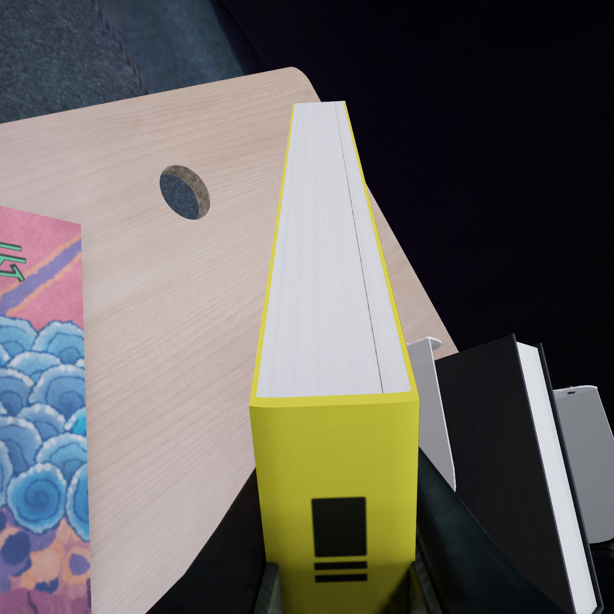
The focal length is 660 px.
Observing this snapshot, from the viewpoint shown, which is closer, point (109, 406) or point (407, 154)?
point (109, 406)

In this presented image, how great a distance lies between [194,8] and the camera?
171.0 cm

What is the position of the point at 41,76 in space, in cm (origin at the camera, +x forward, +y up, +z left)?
(129.9, 45.2, 52.2)

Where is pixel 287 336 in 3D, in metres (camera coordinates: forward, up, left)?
(0.067, -0.003, 0.002)

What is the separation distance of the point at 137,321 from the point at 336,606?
1.361 ft

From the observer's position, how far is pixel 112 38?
57.77 inches

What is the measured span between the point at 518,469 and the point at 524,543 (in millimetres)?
37

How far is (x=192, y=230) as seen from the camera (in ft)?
1.73

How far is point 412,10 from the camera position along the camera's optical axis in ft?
4.67

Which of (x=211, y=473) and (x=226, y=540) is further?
(x=211, y=473)

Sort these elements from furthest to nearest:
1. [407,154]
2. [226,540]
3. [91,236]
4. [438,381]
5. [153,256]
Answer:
[407,154], [153,256], [91,236], [438,381], [226,540]

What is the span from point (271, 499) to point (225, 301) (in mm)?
471

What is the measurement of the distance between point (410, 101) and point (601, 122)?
1.300 feet

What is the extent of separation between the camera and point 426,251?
1.58 metres

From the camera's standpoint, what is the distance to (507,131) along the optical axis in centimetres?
136.1

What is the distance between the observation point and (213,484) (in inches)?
18.17

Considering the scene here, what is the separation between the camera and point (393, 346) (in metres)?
0.06
